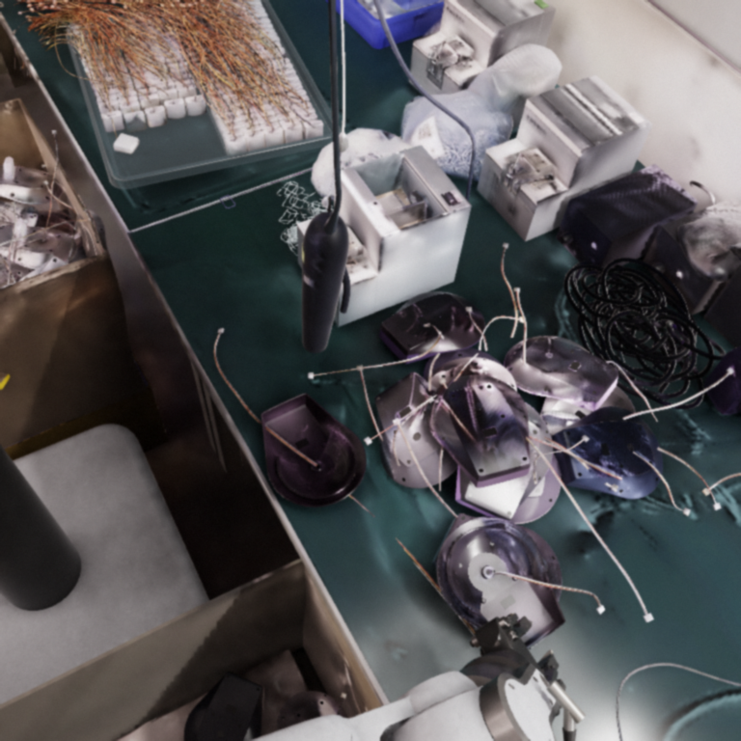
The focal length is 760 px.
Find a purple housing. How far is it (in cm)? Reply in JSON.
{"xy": [487, 556], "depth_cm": 80.4}
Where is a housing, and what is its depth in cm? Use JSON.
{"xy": [547, 354], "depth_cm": 95.7}
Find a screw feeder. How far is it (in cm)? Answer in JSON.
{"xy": [550, 150], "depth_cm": 106.2}
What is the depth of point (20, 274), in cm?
135.8
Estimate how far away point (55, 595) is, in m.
1.233
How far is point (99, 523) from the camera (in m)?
1.338
